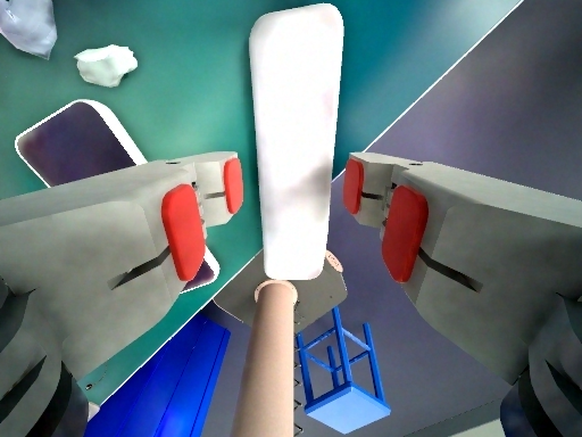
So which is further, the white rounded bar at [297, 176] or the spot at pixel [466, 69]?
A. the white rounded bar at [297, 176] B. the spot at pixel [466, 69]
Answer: B. the spot at pixel [466, 69]
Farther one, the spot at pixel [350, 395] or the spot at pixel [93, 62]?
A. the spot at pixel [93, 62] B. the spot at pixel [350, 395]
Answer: B. the spot at pixel [350, 395]
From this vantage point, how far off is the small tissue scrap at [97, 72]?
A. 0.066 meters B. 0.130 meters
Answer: B. 0.130 meters
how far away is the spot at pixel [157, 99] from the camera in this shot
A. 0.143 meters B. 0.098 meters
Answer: A. 0.143 meters
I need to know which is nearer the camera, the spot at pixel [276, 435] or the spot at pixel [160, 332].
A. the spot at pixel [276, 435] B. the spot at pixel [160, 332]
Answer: B. the spot at pixel [160, 332]
